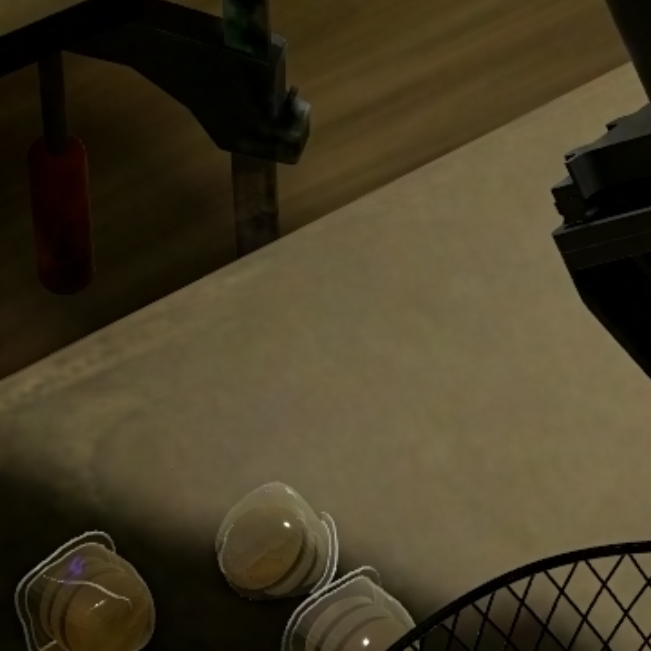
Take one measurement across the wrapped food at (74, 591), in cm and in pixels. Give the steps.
Real size ≈ 4.0 cm
Opposite edges: (16, 591), (150, 591)
Size in pixels = 150 - 16 = 134 px
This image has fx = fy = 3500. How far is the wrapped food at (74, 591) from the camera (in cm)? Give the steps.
Depth = focal length × real size / size in pixels = 3500 × 4.0 / 134 = 104.5 cm
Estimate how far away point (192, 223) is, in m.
2.519
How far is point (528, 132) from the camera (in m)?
1.246
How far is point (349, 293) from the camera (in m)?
1.181
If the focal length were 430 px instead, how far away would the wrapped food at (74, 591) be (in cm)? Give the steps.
Depth = focal length × real size / size in pixels = 430 × 4.0 / 134 = 12.8 cm
